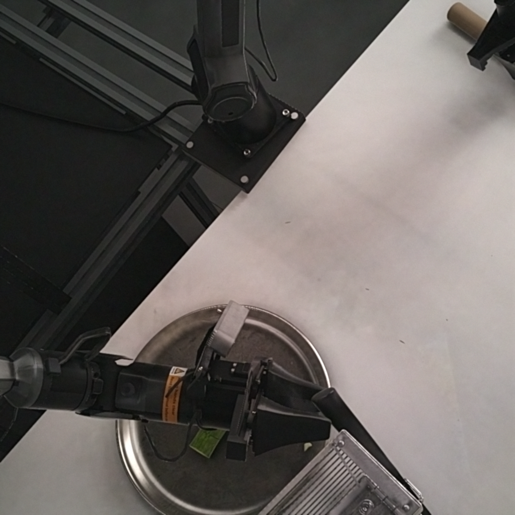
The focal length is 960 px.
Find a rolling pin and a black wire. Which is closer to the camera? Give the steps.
Rolling pin: at (463, 20), depth ≈ 119.5 cm
Black wire: at (31, 111), depth ≈ 137.4 cm
Depths: 119.5 < 137.4
Closer to the camera: rolling pin
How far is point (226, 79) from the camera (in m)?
1.056
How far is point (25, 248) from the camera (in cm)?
130.1
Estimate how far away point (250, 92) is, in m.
1.085
